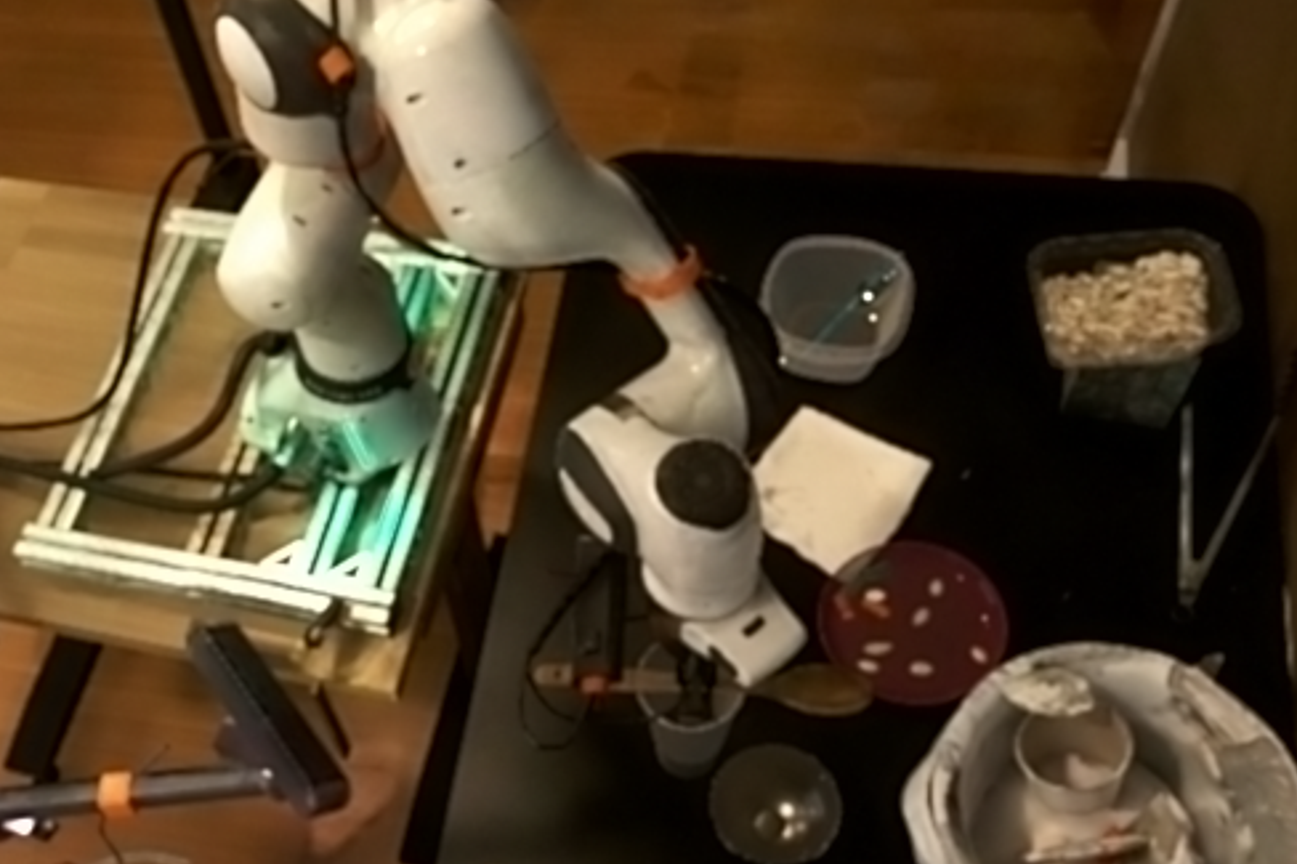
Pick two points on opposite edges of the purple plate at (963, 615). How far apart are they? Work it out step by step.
True size ≈ 18.8 cm
Edge pixels: (818, 623), (1007, 623)
Apparent size = 1007 − 818 = 189 px
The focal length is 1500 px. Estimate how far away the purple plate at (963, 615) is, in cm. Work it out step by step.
Distance from the camera = focal length × true size / apparent size = 1500 × 18.8 / 189 = 149.2 cm
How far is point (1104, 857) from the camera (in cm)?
119.4
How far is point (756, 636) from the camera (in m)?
1.146
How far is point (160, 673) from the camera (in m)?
2.449
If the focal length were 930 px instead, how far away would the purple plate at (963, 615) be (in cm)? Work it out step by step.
Distance from the camera = focal length × true size / apparent size = 930 × 18.8 / 189 = 92.5 cm
